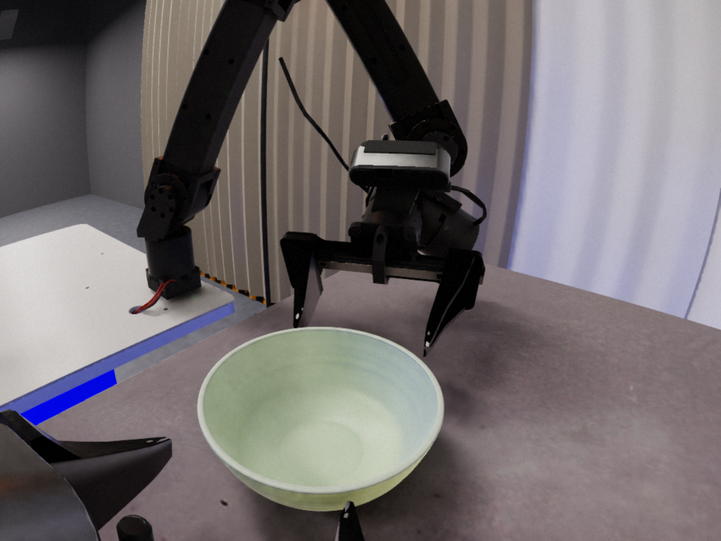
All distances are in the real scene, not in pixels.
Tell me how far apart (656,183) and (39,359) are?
140.3 cm

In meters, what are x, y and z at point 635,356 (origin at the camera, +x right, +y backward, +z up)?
(0.296, -0.313, -0.093)

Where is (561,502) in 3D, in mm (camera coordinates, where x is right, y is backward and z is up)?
(123, -172, -142)

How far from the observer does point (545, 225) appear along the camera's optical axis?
1.100 meters

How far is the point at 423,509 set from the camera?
177mm

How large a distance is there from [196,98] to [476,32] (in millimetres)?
1060

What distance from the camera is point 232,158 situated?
5.847ft

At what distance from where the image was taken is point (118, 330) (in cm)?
32.9

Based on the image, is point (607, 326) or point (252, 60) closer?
point (252, 60)

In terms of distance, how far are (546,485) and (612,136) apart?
3.615 ft

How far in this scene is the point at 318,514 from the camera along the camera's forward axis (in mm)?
172

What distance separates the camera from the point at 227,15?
28.3 cm

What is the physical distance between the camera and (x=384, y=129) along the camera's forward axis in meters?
1.294

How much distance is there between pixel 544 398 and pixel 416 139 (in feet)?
0.836

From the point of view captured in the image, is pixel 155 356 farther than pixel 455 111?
Yes

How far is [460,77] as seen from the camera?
3.519ft

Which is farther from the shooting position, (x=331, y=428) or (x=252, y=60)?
(x=252, y=60)
